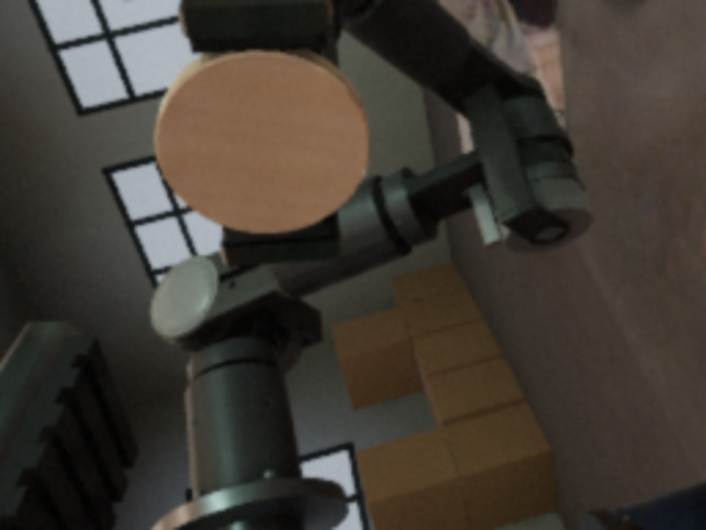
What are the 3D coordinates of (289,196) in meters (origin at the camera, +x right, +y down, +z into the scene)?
(-0.011, -0.012, 0.119)

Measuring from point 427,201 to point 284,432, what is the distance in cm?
25.9

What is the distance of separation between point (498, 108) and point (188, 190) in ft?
1.566

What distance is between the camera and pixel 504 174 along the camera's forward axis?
536 millimetres

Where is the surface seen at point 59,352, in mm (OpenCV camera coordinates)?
(-29, 8, 71)

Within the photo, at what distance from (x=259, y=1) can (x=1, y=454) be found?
6.7 cm

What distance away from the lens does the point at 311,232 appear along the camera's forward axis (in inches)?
4.95

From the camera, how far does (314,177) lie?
0.382 feet

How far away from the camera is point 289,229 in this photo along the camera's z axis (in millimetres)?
123

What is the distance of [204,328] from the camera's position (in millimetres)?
703

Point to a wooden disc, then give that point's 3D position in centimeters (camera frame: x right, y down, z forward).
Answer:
(240, 168), at (-1.9, -1.6, 11.4)

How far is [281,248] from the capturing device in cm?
12.6

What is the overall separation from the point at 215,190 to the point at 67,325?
0.156 ft

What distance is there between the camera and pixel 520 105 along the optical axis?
1.870ft

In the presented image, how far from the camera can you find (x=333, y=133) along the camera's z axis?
0.111 metres
